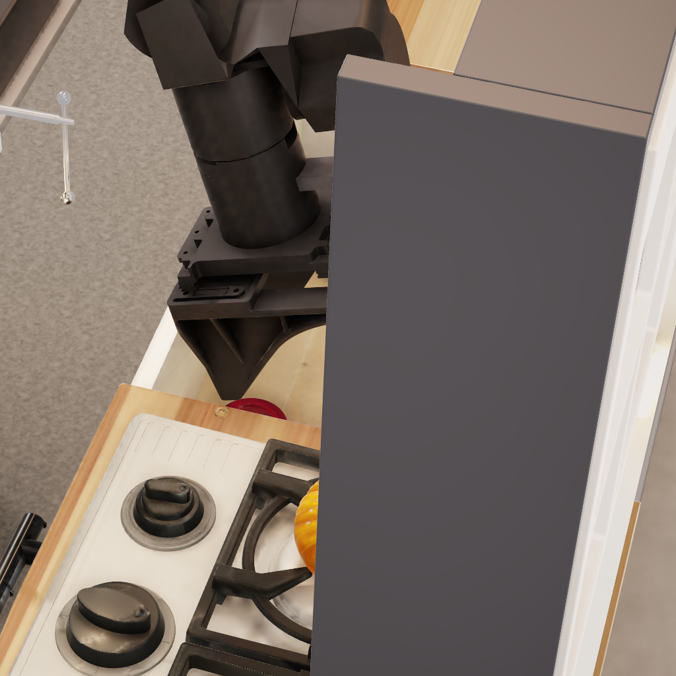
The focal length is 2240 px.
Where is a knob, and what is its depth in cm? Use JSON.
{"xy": [173, 517], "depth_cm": 113.9}
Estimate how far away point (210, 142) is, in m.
1.170
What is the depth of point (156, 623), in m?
1.093
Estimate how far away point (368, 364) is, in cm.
67.5
